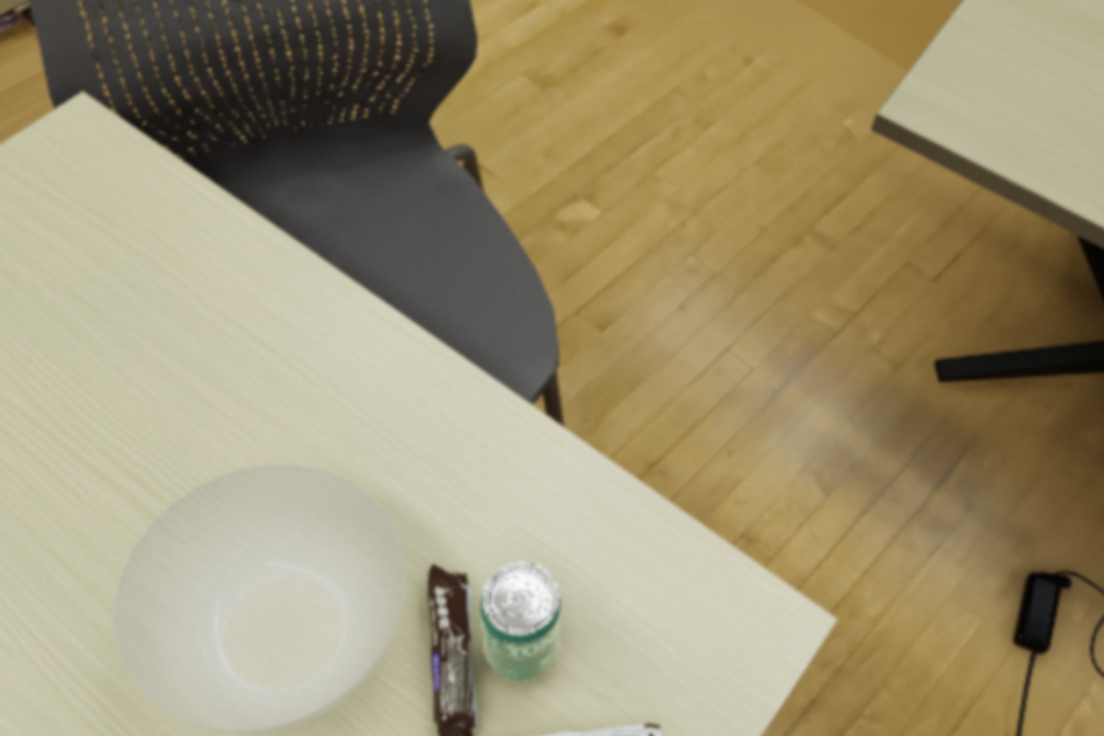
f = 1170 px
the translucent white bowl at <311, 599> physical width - 19.9 centimeters
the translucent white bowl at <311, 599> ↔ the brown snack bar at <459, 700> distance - 15.0 centimeters
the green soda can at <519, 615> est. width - 5.5 centimeters
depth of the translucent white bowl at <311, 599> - 91.7 centimeters
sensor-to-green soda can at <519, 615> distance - 82.5 centimeters
